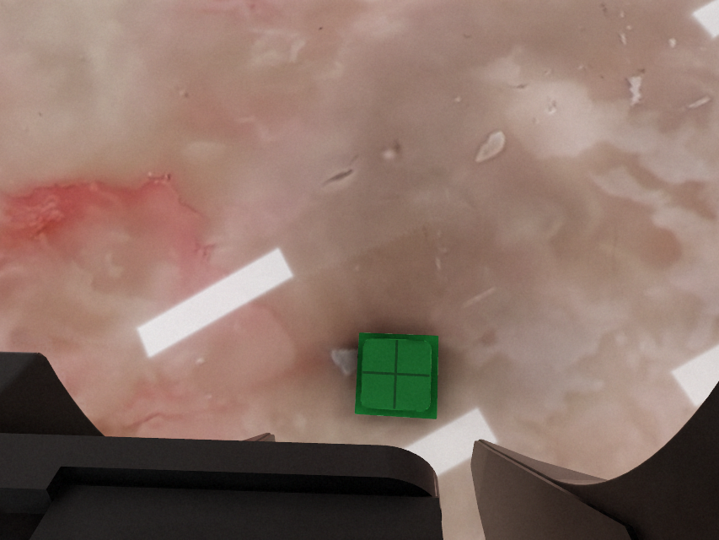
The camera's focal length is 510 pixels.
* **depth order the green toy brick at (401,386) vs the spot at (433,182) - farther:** The spot at (433,182).
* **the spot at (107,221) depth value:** 25.8 cm.
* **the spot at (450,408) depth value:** 21.4 cm.
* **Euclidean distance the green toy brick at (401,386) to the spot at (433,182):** 9.7 cm.
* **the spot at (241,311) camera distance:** 23.7 cm.
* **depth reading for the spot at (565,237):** 22.3 cm.
